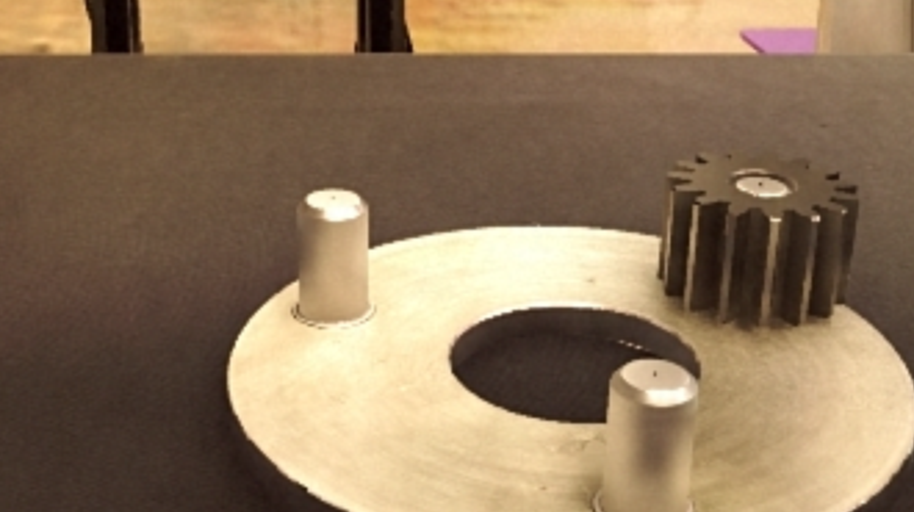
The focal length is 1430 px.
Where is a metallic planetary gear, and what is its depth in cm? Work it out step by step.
Position in the image: (790, 247)
Edge pixels: (662, 231), (853, 248)
Span in pixels = √((853 - 662)² + (248 - 231)²) = 192 px
Physical span ≈ 4.2 cm
Depth = focal length · physical span / span in pixels = 1430 · 4.2 / 192 = 31.3 cm
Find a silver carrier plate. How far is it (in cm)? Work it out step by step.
Position in the image: (832, 422)
Edge pixels: (227, 366), (910, 464)
Span in pixels = √((910 - 227)² + (464 - 366)²) = 690 px
Physical span ≈ 13.1 cm
Depth = focal length · physical span / span in pixels = 1430 · 13.1 / 690 = 27.1 cm
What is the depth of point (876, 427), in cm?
27.0
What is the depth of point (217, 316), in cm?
31.5
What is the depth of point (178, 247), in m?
0.349
